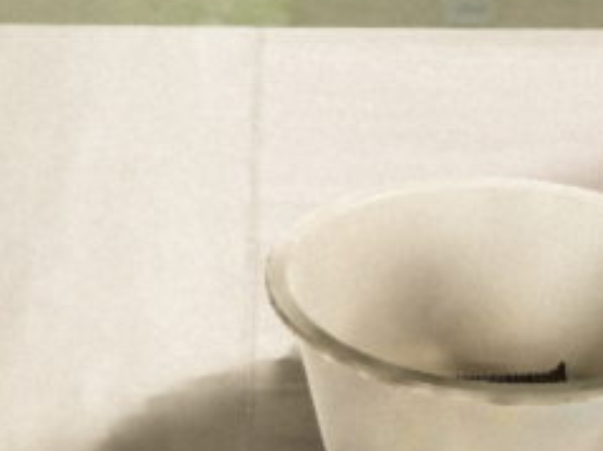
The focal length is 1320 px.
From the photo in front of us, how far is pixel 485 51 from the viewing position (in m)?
0.524

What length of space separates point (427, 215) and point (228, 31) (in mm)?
270

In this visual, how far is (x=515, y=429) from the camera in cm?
22.2

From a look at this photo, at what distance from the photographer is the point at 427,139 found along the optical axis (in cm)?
43.9

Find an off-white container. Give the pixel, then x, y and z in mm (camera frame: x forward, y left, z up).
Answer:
(417,432), at (229, -20, -36)

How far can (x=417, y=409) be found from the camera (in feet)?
0.739

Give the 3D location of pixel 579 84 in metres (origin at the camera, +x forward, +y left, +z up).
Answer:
(0.490, -0.103, 0.053)

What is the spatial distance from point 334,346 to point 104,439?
0.077m

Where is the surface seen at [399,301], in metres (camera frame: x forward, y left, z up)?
(0.294, -0.022, -0.017)

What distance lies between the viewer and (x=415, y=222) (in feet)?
0.955

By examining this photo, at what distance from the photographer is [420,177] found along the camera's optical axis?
41.0 centimetres

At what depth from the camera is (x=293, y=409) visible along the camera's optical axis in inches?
11.54

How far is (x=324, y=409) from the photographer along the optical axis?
0.819 feet

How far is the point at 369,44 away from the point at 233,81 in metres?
0.069

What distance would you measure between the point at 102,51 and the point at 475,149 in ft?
0.539
